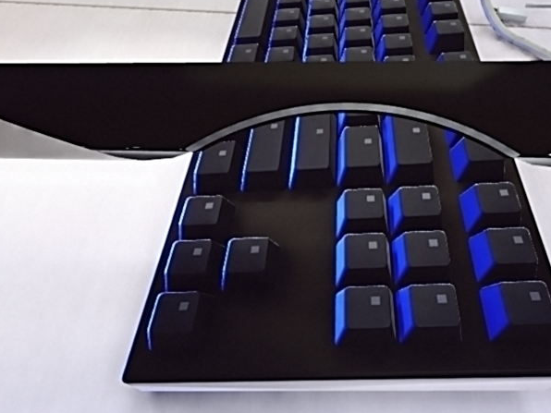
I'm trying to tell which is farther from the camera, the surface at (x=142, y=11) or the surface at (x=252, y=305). the surface at (x=142, y=11)
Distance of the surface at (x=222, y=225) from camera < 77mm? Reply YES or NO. NO
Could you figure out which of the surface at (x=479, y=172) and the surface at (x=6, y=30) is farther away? the surface at (x=6, y=30)
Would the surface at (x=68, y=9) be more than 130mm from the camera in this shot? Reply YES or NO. YES
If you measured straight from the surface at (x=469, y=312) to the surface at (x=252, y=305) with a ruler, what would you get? 67mm
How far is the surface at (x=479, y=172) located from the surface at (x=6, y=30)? 294mm
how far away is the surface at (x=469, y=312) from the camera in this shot 105mm
